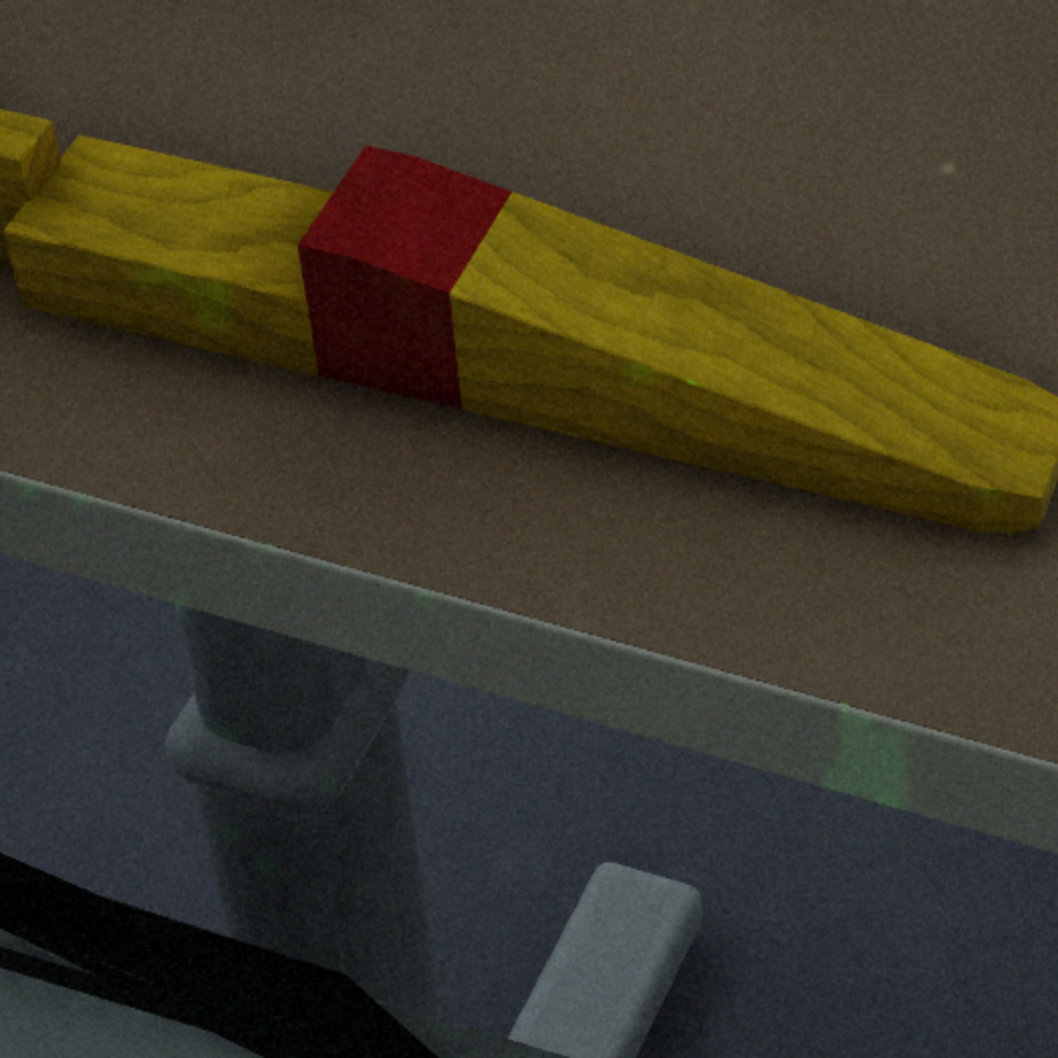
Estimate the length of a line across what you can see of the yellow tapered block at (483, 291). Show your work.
Actual size ≈ 3.3 cm
Edge pixels: (455, 406), (509, 189)
Size in pixels = √((509 − 455)² + (406 − 189)²) = 224 px
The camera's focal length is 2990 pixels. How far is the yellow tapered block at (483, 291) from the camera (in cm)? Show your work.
Distance from the camera = focal length × actual size ÷ size in pixels = 2990 × 3.3 ÷ 224 = 44.0 cm
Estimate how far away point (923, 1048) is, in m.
1.453
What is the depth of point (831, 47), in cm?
50.2
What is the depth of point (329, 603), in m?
0.423
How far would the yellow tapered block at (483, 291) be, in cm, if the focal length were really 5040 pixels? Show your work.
Distance from the camera = focal length × actual size ÷ size in pixels = 5040 × 3.3 ÷ 224 = 74.2 cm
